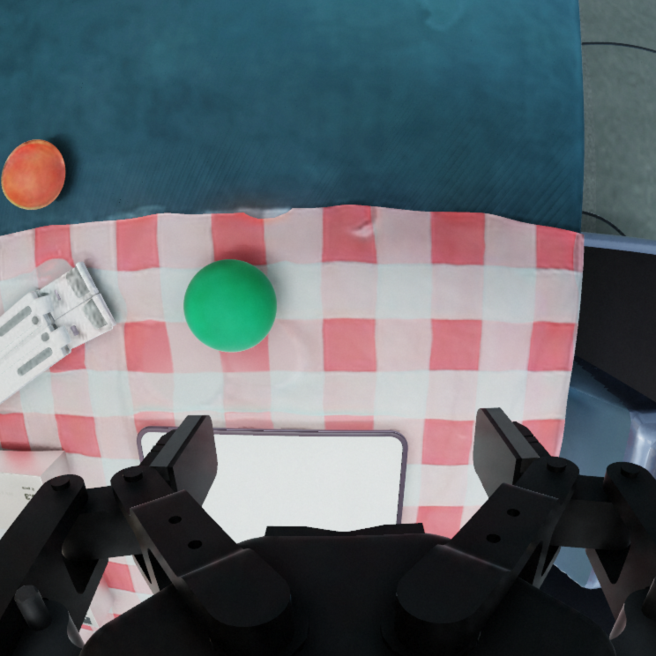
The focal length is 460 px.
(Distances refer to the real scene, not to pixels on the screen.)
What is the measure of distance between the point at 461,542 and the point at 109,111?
1.231ft

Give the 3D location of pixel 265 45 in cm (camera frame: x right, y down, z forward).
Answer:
(-4.7, -21.3, 30.4)

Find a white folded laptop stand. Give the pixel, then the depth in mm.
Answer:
(33, 330), 333 mm

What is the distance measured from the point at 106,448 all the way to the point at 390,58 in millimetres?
394

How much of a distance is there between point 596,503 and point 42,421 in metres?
0.427

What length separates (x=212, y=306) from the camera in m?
0.283

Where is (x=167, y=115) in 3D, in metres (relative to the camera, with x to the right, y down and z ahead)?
(-0.121, -0.163, 0.315)

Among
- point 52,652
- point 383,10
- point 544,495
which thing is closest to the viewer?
point 52,652

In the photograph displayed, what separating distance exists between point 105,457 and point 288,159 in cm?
29.5

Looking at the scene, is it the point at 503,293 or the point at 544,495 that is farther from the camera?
the point at 503,293

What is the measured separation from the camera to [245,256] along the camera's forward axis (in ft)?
1.103

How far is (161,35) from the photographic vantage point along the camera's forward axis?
0.301m

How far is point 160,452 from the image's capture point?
11.5 centimetres

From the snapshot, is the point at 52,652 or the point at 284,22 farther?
the point at 284,22

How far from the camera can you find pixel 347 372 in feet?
1.156

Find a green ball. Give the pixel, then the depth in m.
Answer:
(239, 289), 0.286 m

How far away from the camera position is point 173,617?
59 millimetres

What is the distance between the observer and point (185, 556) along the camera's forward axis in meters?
0.066

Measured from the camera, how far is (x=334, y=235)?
0.332 metres
